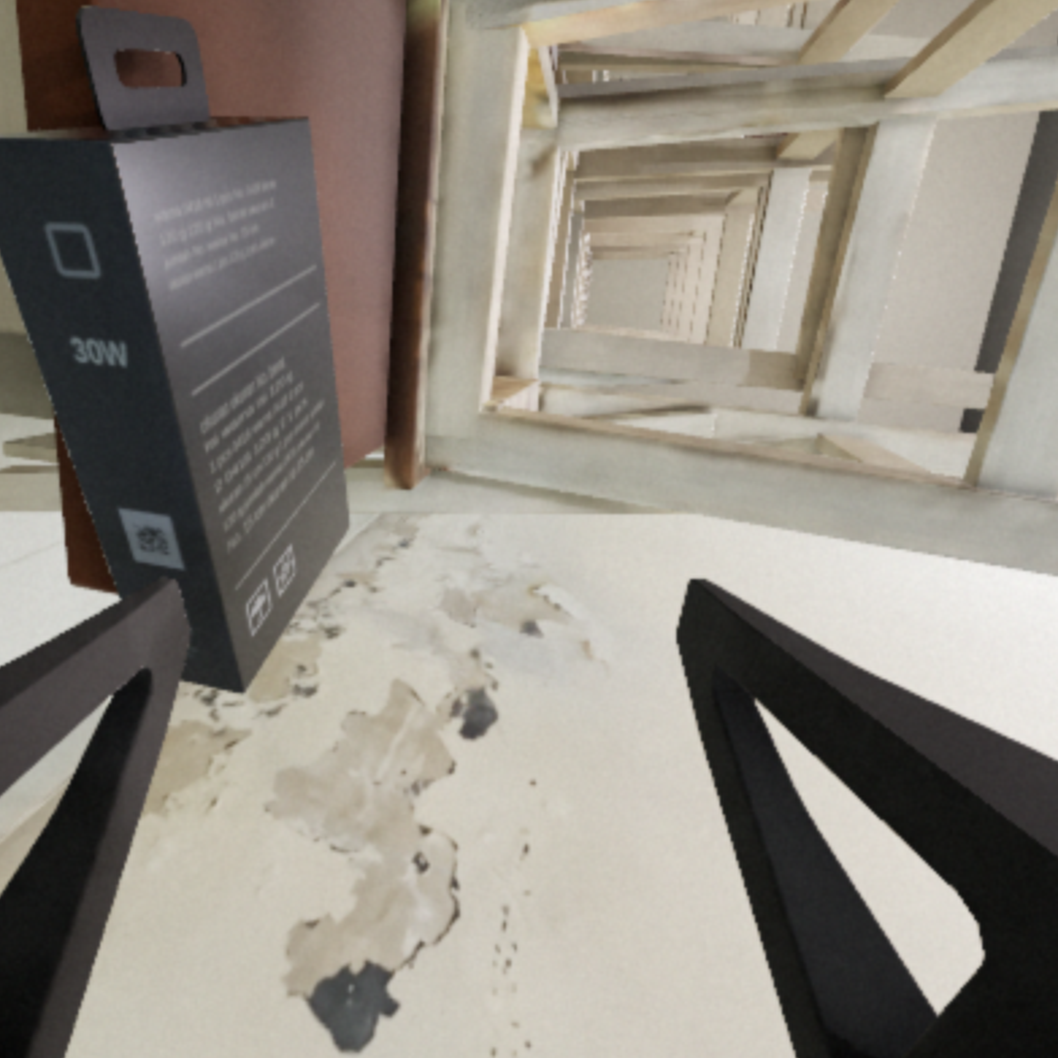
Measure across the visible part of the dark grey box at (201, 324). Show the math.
Physical size ≈ 17.7 cm
Opposite edges: (90, 5), (300, 605)
Size in the image = √((300 − 90)² + (605 − 5)²) = 636 px
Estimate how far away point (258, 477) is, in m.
0.192
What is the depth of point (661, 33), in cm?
87.9
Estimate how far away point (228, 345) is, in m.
0.169
